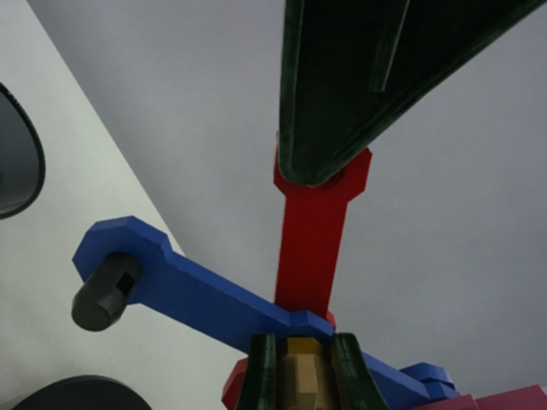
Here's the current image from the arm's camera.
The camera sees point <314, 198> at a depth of 11.0 cm.
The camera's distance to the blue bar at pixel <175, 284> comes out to 11.1 cm.
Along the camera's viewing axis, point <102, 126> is 43.5 cm out.
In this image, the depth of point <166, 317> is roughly 40.3 cm.
